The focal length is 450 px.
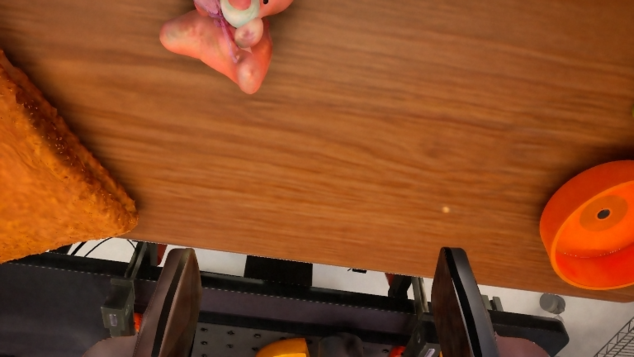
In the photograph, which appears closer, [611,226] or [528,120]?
[528,120]

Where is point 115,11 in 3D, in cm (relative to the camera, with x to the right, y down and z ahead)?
(-10.0, -8.2, 22.4)

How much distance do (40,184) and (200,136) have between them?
9.8cm

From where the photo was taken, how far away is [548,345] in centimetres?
45.2

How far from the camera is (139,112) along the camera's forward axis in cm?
26.2

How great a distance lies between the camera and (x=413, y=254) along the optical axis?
0.336 metres

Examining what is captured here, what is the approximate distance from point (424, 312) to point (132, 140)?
27.1cm

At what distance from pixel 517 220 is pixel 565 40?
12.8 centimetres

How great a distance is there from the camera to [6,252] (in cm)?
31.4

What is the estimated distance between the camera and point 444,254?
0.405 feet

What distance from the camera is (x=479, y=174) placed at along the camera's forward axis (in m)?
0.284

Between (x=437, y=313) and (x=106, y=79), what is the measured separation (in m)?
0.213

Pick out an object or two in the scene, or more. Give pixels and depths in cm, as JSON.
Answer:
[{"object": "pink plush toy", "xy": [243, 32], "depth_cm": 19.2}]

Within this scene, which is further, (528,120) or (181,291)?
(528,120)

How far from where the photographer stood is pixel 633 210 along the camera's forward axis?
0.292m

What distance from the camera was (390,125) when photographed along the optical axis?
0.262 m

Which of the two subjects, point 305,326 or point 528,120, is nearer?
point 528,120

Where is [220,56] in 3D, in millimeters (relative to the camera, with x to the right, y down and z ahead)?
(-44, -55, 205)
